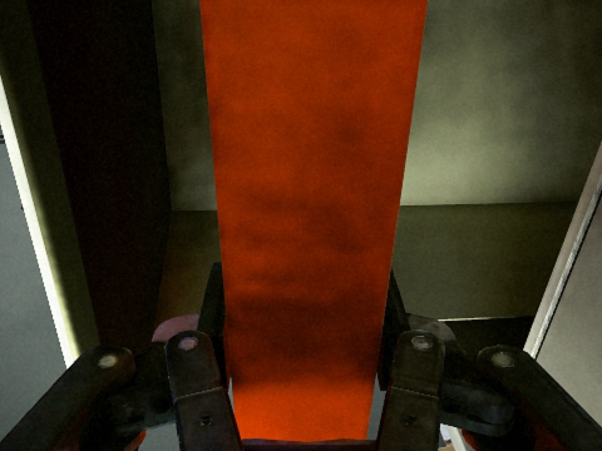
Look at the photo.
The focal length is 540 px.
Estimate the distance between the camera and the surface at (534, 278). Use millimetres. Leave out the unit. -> 462
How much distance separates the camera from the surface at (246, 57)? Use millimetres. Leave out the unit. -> 101
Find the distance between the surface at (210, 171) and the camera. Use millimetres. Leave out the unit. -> 509
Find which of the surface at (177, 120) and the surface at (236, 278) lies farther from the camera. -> surface at (177, 120)
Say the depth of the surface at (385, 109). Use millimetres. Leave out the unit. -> 108
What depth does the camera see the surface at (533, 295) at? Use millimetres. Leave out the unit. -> 443
